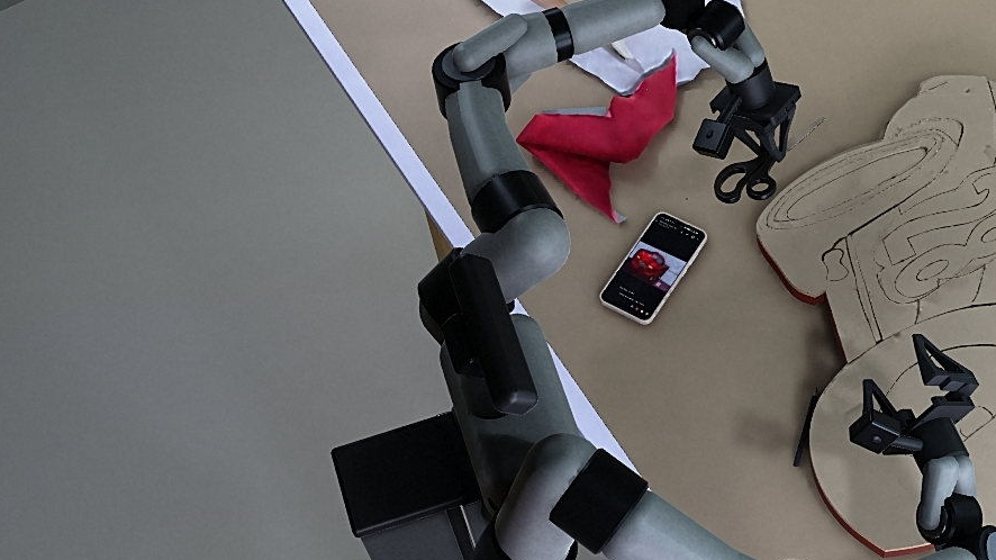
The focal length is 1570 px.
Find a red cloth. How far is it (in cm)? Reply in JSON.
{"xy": [567, 144], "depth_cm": 217.3}
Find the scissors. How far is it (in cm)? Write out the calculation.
Pixel: (761, 170)
Opposite edges: (715, 181), (769, 175)
Apparent span = sqrt((769 - 715)^2 + (181 - 175)^2) = 54 px
True span ≈ 6.9 cm
Distance = focal length * true span / apparent span = 1570 * 6.9 / 54 = 200.6 cm
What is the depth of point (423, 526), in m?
1.744
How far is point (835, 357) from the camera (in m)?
2.017
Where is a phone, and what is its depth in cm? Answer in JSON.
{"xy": [660, 237], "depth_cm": 210.8}
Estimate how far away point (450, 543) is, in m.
1.805
